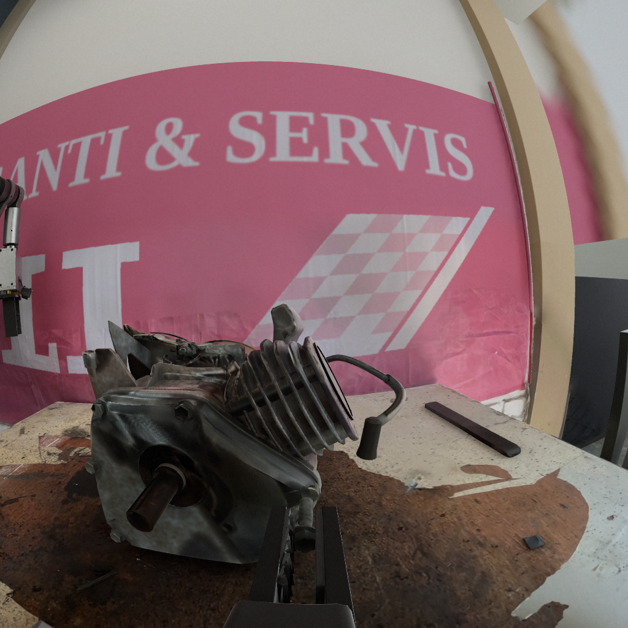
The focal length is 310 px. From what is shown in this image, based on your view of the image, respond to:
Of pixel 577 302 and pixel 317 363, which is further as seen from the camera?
pixel 577 302

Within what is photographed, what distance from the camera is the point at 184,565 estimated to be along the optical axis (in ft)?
0.635

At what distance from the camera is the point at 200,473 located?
0.194 metres

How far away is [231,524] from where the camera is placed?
0.192 m

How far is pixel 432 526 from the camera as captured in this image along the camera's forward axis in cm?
24.4

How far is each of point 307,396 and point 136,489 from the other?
16.5 centimetres

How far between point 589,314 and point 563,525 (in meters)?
1.762

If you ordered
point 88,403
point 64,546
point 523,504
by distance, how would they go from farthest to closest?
1. point 88,403
2. point 523,504
3. point 64,546

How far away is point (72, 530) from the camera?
0.197 meters

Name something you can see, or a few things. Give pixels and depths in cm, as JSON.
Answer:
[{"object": "grey metal engine block", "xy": [313, 405], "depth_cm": 21.7}, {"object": "dark flat metal file", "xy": [470, 427], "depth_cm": 45.0}]

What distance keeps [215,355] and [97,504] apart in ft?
0.812

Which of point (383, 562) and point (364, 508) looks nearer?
point (383, 562)

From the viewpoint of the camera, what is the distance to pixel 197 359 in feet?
0.886

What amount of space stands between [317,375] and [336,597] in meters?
0.147

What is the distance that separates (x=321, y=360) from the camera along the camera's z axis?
0.750 feet

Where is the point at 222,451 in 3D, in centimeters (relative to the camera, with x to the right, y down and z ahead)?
(-6.2, 9.3, 18.9)

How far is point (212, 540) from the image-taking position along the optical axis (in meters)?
0.190

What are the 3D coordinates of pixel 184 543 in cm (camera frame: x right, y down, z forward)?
(-10.7, 18.9, 18.8)
